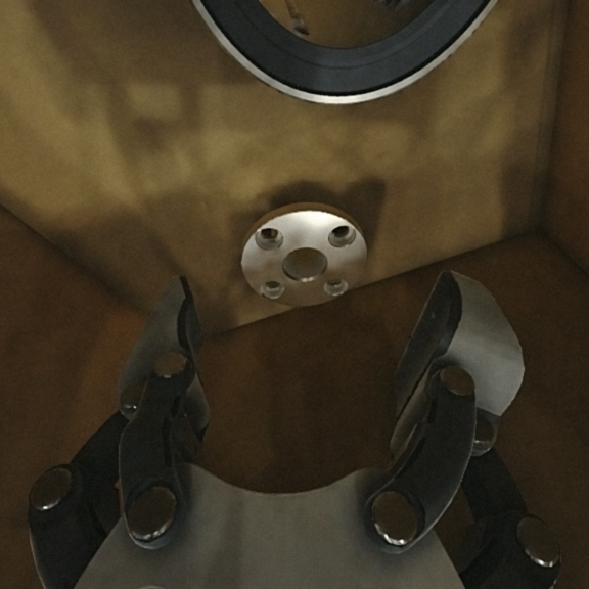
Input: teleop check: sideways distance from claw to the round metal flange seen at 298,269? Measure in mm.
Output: left: 6 mm
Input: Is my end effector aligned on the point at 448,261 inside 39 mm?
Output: no
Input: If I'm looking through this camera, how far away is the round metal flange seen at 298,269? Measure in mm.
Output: approx. 155 mm
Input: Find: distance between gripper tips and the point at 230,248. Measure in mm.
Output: approx. 58 mm
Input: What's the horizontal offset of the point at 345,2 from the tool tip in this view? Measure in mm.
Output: right: 5 mm
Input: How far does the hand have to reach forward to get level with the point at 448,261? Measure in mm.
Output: approx. 47 mm
